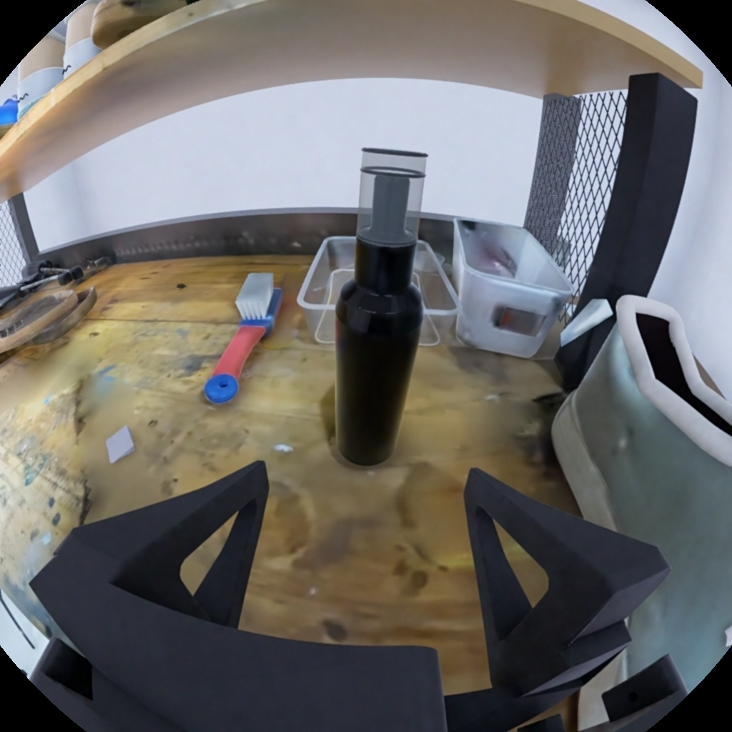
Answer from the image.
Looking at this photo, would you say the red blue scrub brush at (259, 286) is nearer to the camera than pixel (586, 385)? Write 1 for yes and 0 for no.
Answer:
0
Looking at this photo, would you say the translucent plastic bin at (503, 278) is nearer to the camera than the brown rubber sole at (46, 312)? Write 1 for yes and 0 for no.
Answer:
1
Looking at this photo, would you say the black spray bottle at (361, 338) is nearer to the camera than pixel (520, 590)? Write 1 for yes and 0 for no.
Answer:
0
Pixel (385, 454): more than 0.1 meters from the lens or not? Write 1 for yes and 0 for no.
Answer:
1
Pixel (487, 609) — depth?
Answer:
7.4 centimeters
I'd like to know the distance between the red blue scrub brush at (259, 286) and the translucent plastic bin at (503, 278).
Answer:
20.7 centimeters
